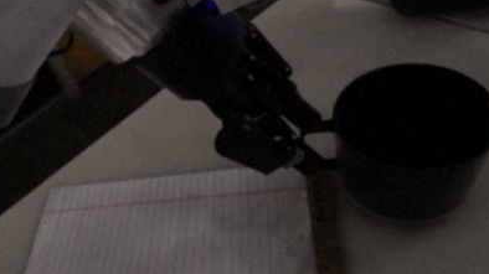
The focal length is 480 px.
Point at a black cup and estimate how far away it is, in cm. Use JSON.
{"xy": [423, 161], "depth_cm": 46.1}
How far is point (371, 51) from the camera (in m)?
0.59
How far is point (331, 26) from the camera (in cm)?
63.4
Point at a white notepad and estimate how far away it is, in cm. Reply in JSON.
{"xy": [186, 247], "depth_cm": 44.7}
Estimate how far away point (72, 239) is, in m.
0.48
